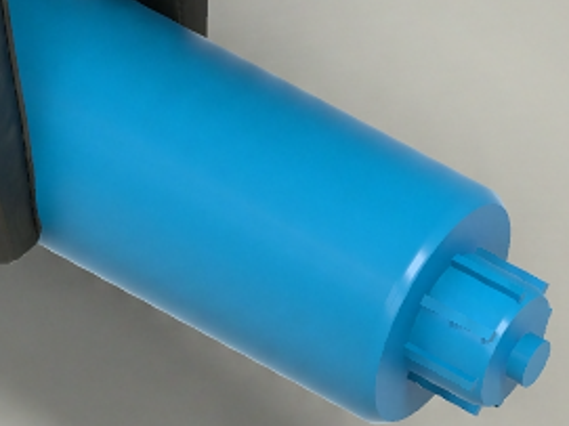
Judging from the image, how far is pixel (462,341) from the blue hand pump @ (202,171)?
~34mm
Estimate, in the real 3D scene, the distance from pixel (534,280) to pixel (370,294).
~20mm
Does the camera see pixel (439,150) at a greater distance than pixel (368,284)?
Yes
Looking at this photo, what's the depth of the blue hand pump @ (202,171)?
~559mm
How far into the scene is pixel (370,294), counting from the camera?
~550mm
